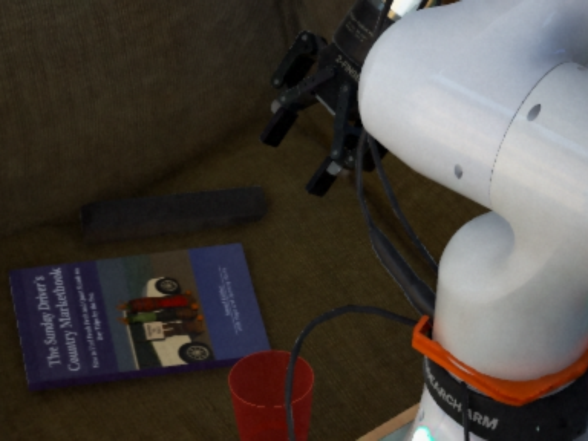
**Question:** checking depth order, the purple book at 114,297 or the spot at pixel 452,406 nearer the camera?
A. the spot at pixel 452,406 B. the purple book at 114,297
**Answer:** A

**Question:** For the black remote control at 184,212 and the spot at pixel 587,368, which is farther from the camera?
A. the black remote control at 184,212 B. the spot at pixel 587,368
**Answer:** A

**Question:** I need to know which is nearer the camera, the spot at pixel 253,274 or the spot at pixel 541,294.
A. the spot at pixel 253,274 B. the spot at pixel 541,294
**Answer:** B

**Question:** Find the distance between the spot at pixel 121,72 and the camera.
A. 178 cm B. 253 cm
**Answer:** B

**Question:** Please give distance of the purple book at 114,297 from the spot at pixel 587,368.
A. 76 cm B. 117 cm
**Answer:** A

